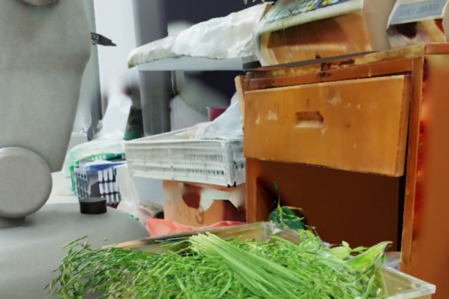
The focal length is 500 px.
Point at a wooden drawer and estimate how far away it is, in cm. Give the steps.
Position in the image: (345, 111)
Opposite edges: (325, 167), (328, 82)
Size in the image = sqrt((328 - 325)^2 + (167 - 82)^2) = 85 px
Actual size: about 13.6 cm
Depth = focal length * actual size / size in the image = 500 * 13.6 / 85 = 80.0 cm
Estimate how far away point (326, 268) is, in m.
0.674
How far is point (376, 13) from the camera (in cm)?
72.6
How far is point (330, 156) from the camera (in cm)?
80.3
